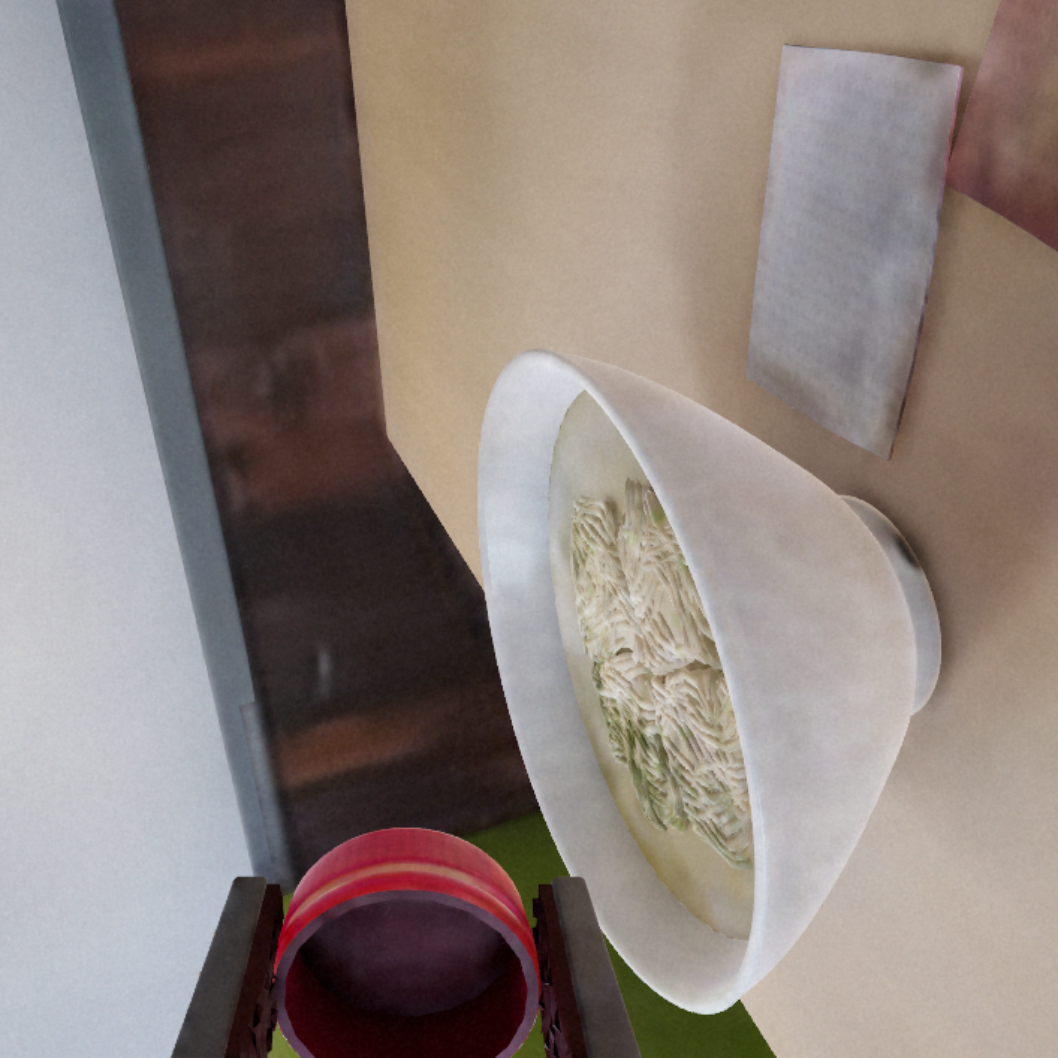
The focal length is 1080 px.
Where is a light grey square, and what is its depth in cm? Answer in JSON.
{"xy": [843, 183], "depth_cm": 32.5}
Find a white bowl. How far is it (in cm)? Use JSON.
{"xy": [820, 717], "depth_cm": 25.6}
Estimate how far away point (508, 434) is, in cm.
39.4
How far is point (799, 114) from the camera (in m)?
0.34
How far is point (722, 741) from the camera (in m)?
0.30
